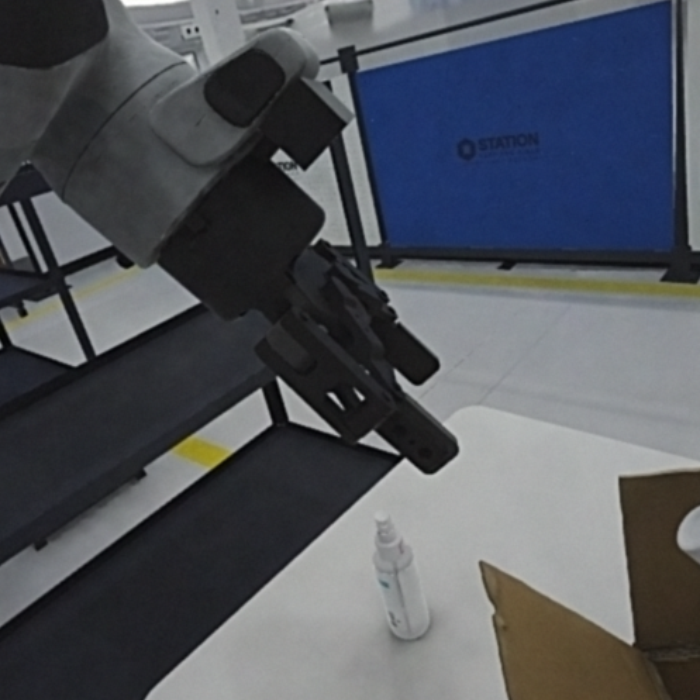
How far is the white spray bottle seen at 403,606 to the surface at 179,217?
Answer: 46.0 centimetres
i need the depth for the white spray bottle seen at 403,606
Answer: 58.1 centimetres
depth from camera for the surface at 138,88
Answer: 23.9 centimetres
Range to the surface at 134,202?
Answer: 24.8 centimetres
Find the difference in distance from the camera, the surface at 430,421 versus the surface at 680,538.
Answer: 8.3 centimetres
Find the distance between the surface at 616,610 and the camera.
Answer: 58.2 centimetres
